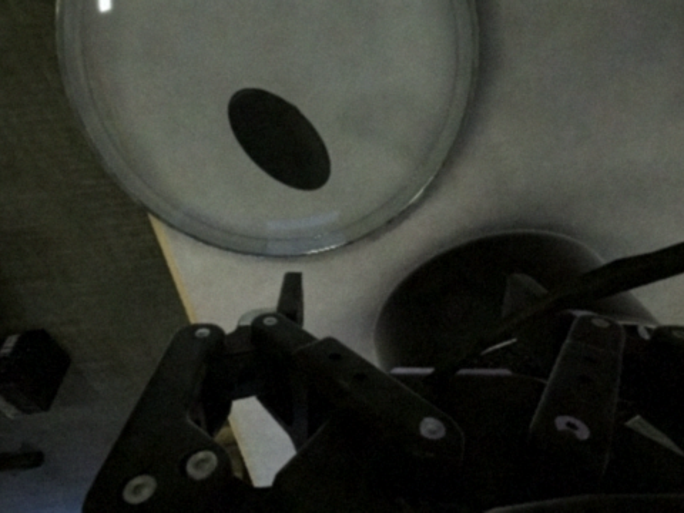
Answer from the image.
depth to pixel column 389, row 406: 3 in.
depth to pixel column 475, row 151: 11 in.
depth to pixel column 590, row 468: 3 in.
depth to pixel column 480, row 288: 11 in.
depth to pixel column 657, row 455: 3 in.
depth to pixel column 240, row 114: 7 in.
